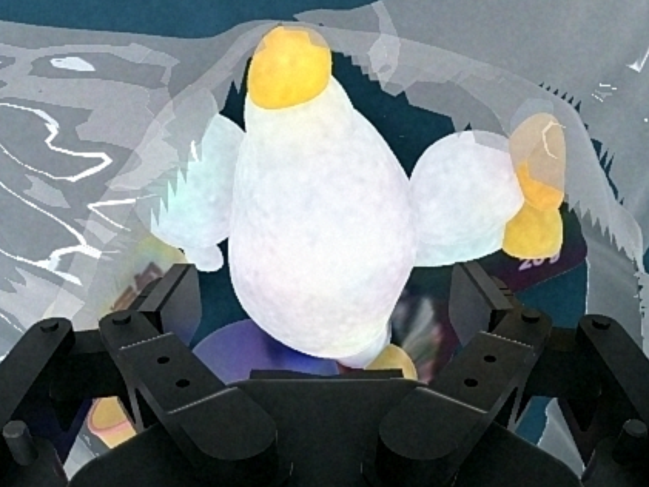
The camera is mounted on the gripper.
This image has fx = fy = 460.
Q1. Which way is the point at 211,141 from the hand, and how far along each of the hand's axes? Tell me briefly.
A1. 4.0 centimeters to the left, 4.7 centimeters up and 1.3 centimeters forward to get there.

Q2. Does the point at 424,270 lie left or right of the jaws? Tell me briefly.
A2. It's right for the point at 424,270.

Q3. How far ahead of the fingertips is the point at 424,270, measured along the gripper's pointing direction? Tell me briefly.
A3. Looks like 2.9 centimeters.

